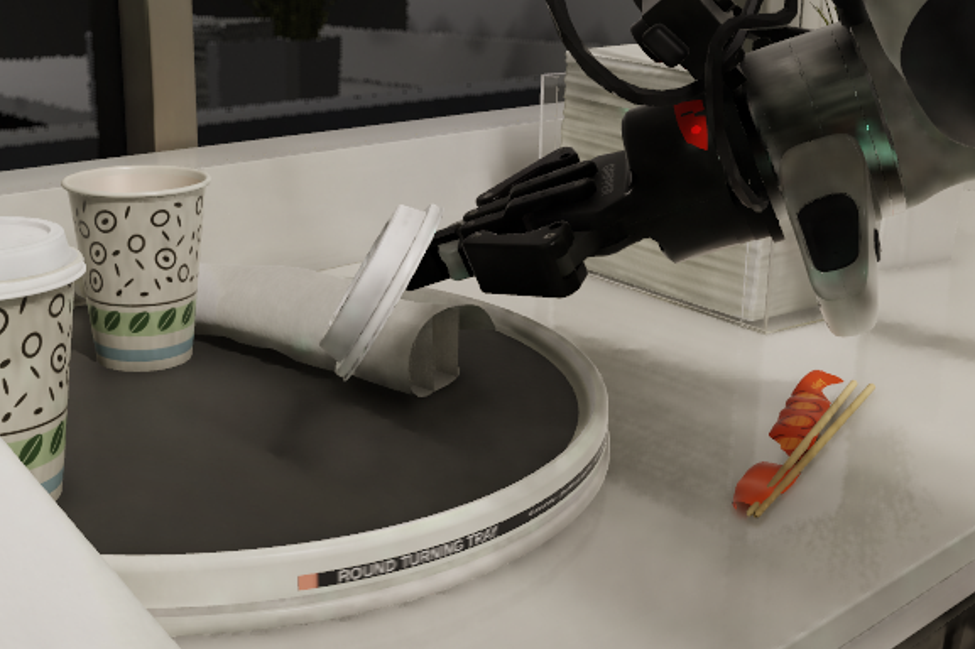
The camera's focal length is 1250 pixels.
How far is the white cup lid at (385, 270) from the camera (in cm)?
56.3
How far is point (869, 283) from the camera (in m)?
0.50
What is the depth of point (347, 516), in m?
0.56
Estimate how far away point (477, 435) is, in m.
0.65
